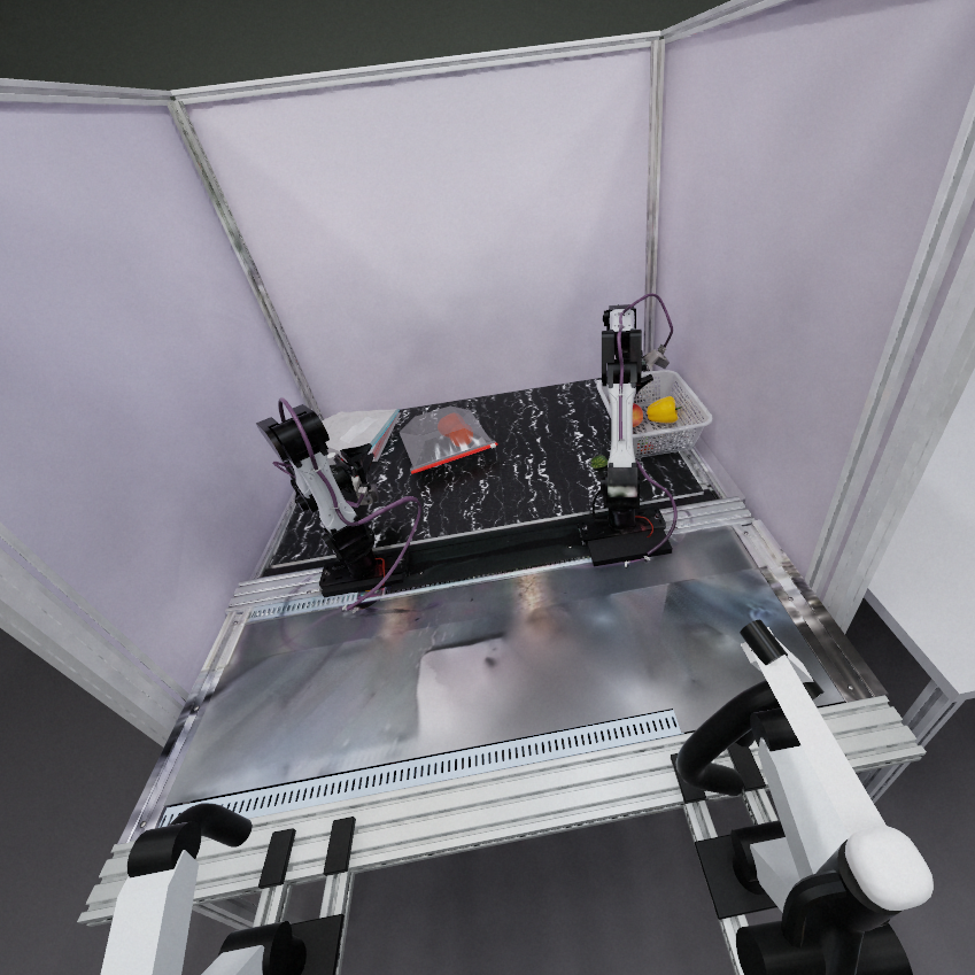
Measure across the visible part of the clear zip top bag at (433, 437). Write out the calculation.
Actual size ≈ 24.3 cm
Edges: (405, 447), (480, 423)
Size in the image = sqrt((480 - 405)^2 + (447 - 423)^2) = 79 px
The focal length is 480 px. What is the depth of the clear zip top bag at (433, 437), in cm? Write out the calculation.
Distance = focal length * actual size / size in the image = 480 * 24.3 / 79 = 147.6 cm
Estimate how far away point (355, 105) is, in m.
1.238
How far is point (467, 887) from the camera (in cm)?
124.9
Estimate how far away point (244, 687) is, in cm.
92.2
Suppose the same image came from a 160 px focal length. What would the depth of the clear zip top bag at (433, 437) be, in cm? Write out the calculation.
Distance = focal length * actual size / size in the image = 160 * 24.3 / 79 = 49.2 cm
